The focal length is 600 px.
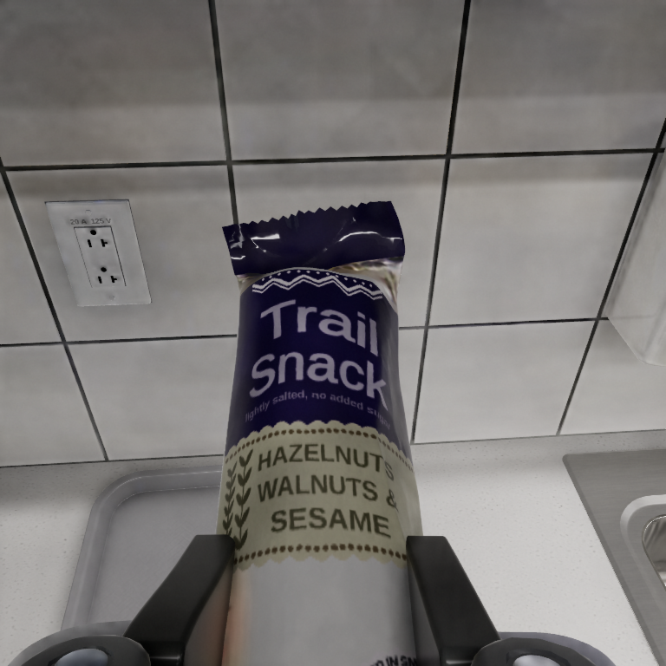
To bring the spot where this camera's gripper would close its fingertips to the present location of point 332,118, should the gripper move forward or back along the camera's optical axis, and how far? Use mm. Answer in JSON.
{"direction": "forward", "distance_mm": 432}

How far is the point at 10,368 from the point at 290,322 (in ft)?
2.172

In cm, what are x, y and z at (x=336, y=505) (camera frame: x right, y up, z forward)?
(0.1, -2.6, 9.2)

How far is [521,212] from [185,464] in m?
0.516

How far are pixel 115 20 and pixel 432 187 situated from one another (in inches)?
12.02

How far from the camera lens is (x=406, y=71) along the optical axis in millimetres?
510

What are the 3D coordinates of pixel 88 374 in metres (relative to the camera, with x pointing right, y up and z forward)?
(-0.281, -0.047, 0.693)

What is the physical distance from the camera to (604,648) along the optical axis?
608 mm

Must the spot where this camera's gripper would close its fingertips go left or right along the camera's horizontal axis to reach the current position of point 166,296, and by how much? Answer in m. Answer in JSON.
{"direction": "left", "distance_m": 0.174}

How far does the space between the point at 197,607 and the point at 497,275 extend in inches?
24.33

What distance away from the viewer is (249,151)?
0.543 m

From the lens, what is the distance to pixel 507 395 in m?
0.767

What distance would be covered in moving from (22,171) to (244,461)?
21.16 inches

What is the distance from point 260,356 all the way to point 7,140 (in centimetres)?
51.3

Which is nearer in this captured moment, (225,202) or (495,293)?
(225,202)

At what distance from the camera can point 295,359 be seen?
4.51 inches

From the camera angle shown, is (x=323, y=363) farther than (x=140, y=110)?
No

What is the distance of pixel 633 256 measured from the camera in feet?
2.078

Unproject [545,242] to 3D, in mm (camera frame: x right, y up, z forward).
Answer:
(222, 95, 628)

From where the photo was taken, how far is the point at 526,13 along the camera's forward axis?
0.489m

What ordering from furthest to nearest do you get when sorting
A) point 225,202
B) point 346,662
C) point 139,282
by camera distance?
point 139,282
point 225,202
point 346,662

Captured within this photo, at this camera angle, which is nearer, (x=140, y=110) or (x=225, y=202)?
(x=140, y=110)

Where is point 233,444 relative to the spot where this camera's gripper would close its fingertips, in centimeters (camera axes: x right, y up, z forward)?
(-1.6, 2.3, 1.1)

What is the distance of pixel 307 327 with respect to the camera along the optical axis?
0.400ft

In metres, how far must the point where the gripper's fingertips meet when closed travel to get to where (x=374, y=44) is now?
0.487

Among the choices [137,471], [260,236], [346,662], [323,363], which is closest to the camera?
[346,662]

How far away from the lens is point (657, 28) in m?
0.504
